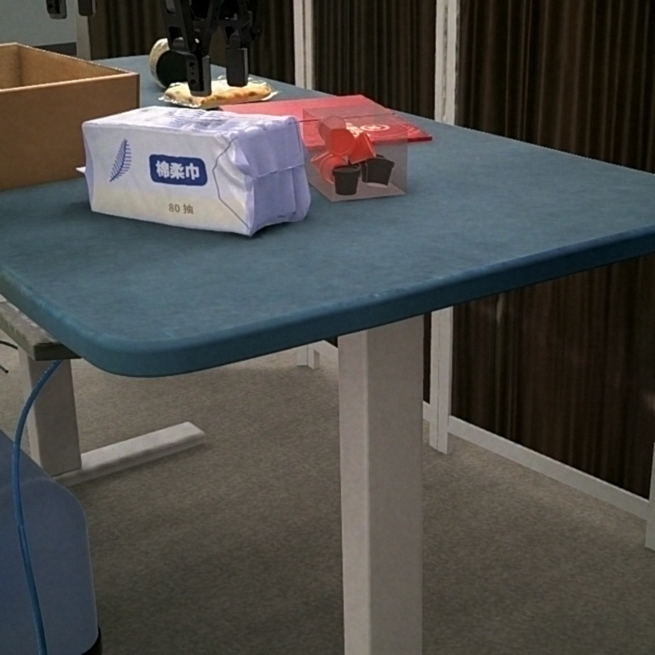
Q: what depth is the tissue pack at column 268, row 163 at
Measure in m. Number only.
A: 1.14
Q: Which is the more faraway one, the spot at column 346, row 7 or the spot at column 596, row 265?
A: spot at column 346, row 7
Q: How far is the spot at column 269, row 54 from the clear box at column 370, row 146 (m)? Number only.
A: 1.32
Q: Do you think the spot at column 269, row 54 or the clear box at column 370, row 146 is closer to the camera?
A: clear box at column 370, row 146
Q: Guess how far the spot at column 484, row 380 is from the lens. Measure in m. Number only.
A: 2.19
